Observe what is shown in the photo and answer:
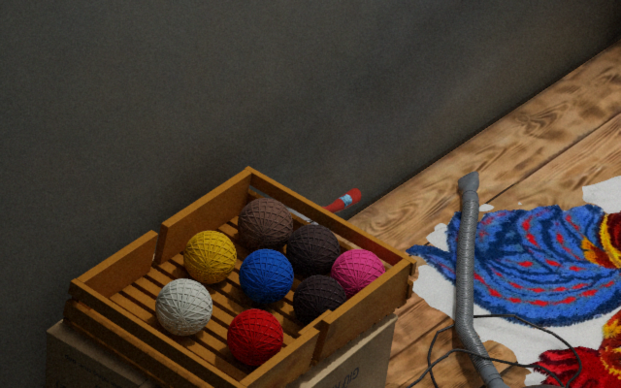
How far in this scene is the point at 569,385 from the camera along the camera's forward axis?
4446mm

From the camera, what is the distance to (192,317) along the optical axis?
3991 millimetres

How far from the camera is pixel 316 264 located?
4142 millimetres

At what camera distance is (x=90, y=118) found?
3967 mm

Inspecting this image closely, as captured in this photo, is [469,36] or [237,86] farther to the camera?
[469,36]

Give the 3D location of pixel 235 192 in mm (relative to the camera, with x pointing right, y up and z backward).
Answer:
(-130, 3, -4257)

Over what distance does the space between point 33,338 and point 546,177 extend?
4.227 feet

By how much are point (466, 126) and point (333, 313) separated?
1.13m

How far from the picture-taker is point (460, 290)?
4.59 metres

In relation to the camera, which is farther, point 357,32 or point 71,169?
point 357,32

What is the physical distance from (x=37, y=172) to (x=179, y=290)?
303 mm

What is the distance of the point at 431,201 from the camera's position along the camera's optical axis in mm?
4869

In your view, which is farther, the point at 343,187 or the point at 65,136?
the point at 343,187

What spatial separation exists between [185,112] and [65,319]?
1.366 ft

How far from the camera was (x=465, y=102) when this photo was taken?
4976 mm

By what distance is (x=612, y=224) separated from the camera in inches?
190.92

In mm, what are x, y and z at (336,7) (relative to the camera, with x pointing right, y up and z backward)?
(46, 335, -4408)

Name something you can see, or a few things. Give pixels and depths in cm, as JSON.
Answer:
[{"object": "roller", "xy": [349, 199], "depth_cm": 458.2}, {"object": "handheld vacuum cleaner", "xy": [466, 181], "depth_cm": 487.7}]
